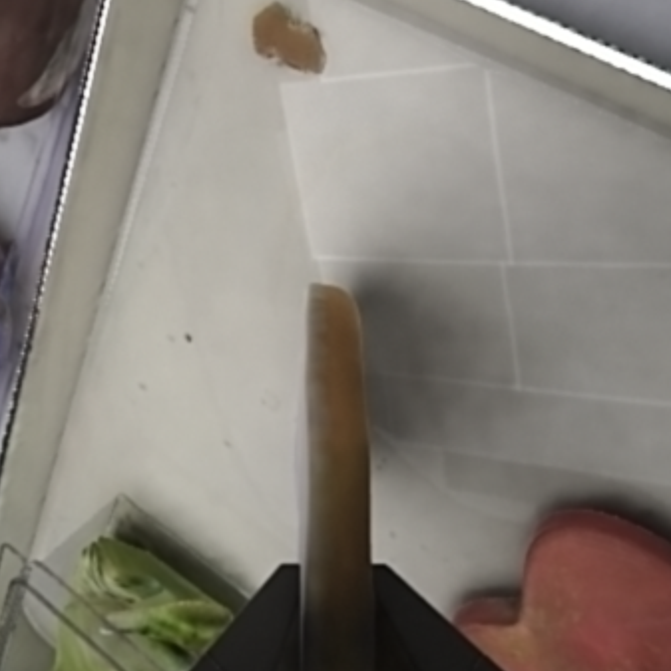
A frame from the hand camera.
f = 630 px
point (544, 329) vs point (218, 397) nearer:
point (544, 329)
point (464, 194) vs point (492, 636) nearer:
point (464, 194)
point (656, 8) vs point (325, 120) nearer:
point (656, 8)
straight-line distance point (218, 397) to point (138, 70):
11.7 centimeters
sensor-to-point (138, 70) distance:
17.7 centimeters
